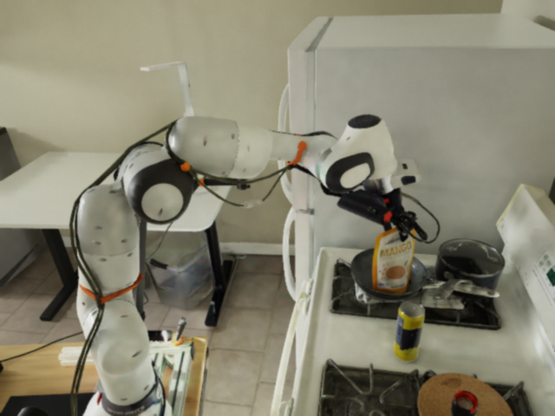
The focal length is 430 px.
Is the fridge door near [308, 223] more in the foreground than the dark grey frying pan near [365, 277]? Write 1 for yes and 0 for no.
0
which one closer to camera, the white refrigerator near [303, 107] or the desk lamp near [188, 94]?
The white refrigerator
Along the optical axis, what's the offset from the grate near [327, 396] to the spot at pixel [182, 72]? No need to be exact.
1.1 metres
